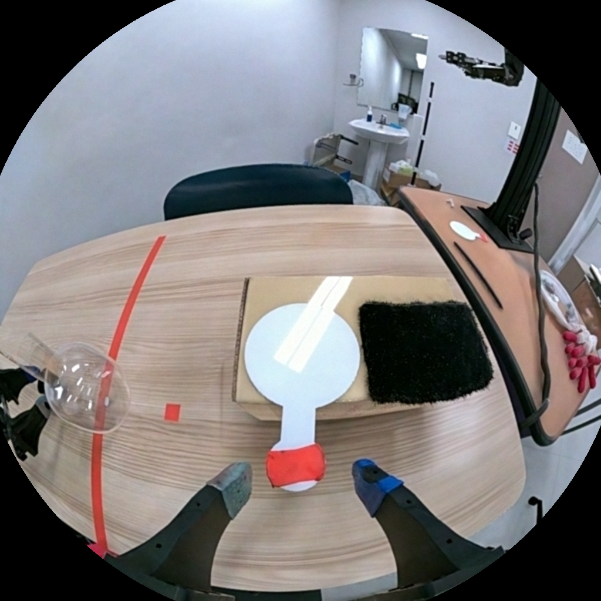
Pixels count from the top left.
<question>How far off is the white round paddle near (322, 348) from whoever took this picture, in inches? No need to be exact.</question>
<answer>5 in</answer>
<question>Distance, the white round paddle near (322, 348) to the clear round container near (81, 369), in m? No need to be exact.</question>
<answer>0.22 m</answer>
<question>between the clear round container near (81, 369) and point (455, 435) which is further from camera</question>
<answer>Point (455, 435)</answer>
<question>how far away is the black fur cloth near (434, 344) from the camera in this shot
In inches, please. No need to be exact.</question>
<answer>5 in</answer>
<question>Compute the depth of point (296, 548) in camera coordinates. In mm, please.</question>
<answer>114 mm</answer>
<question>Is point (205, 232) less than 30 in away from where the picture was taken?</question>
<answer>Yes</answer>
